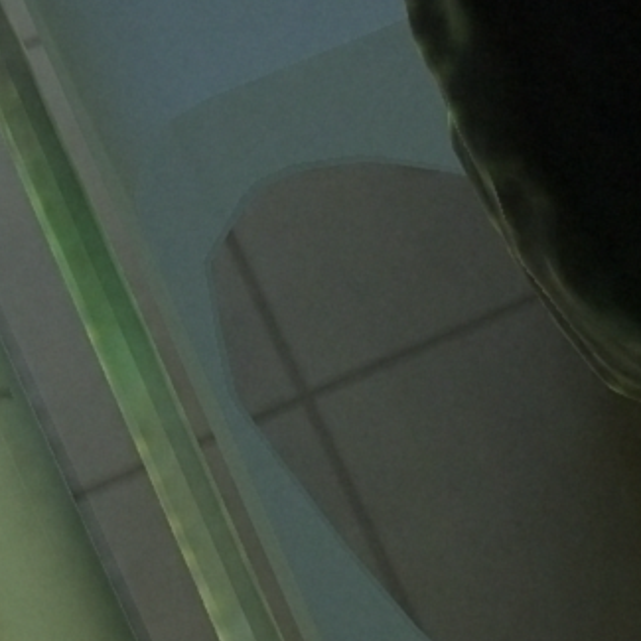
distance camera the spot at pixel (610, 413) Around 1.22 metres
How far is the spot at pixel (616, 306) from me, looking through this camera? Around 1.06 metres
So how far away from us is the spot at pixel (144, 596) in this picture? Around 1.21 metres
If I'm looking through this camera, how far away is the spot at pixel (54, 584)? Around 1.20 metres
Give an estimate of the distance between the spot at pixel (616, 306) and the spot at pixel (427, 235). Around 0.18 metres
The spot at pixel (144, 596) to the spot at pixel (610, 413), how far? Around 0.11 metres
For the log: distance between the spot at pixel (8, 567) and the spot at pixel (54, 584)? Around 0.01 metres
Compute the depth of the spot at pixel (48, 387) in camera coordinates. Around 1.24 metres
